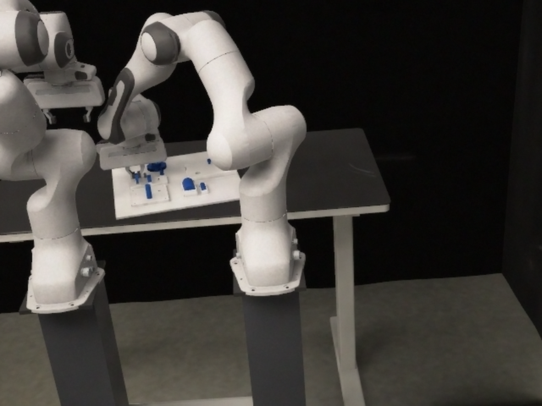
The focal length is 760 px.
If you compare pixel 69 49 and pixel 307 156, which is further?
pixel 307 156

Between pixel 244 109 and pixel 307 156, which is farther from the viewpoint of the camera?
pixel 307 156

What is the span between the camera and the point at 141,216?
7.158ft

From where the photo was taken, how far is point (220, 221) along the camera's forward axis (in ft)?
7.061

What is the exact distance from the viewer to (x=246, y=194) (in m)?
1.779

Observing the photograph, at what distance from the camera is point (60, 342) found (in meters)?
1.908

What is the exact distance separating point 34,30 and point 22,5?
13.4cm

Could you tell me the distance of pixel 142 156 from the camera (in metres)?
2.300

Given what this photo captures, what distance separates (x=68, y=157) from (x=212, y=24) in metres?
0.446

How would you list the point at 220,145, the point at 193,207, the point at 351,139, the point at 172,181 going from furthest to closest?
the point at 351,139
the point at 172,181
the point at 193,207
the point at 220,145

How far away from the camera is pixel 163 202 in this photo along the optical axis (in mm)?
2234

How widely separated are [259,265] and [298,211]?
40.2cm

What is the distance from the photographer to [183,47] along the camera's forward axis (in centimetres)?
178.6

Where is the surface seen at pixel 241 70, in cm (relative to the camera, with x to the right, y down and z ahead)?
(-6.6, -30.0, 173.3)

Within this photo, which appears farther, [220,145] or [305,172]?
[305,172]

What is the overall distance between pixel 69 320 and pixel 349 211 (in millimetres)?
811

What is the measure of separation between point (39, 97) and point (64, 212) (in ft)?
1.325

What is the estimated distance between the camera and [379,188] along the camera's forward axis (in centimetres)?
223.4

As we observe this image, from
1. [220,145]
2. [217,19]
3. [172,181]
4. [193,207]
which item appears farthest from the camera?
[172,181]

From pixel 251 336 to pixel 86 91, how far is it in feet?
2.529

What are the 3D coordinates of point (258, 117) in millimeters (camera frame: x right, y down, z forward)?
(-28, -194, 1723)

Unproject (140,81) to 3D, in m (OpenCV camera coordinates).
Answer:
(-0.340, -0.315, 1.985)

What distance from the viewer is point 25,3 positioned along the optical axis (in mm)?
1581
